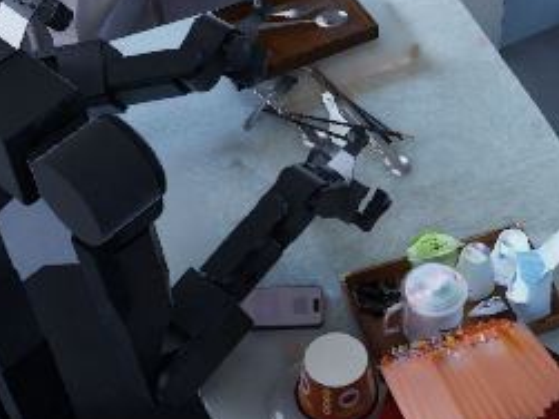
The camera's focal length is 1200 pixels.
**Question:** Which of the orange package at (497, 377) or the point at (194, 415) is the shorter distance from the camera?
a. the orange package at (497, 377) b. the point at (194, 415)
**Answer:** a

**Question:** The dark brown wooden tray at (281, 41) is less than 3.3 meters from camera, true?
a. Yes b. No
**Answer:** a

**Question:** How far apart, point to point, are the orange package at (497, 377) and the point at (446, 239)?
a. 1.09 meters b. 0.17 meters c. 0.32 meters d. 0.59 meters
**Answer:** c

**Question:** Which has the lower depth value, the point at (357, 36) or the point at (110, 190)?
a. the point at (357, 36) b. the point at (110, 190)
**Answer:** b

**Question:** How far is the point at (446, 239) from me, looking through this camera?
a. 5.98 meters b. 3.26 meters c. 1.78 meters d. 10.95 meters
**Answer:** c

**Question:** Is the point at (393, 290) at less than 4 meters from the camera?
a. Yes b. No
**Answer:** a

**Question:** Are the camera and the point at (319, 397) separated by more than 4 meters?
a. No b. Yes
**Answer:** a

